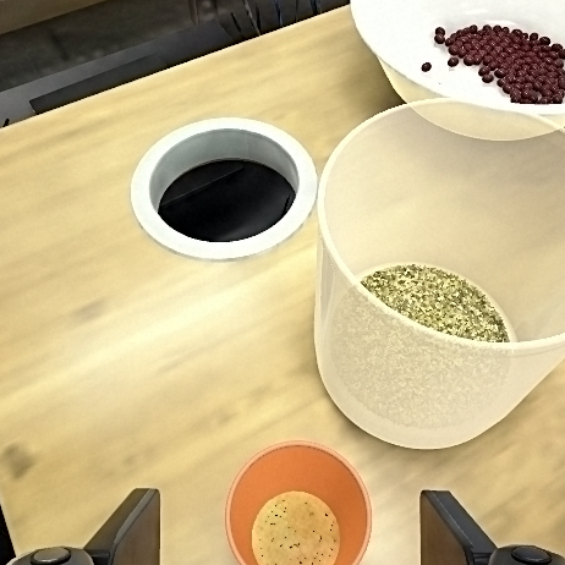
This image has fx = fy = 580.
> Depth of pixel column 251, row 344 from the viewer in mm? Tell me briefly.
It's 245 millimeters away.
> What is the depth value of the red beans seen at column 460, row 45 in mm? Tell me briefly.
335 millimeters or so.
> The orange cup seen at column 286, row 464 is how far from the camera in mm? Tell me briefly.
181 millimeters, roughly.
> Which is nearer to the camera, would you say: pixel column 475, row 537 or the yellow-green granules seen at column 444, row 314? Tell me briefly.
I'd say pixel column 475, row 537.
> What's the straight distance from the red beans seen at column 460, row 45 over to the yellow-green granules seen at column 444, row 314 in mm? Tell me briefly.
Close to 184 millimeters.
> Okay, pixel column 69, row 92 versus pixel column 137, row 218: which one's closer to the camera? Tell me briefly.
Pretty sure it's pixel column 137, row 218.
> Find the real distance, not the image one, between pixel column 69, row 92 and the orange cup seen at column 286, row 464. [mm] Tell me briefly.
Around 1359 millimeters.
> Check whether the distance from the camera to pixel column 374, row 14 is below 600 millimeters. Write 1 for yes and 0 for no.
1
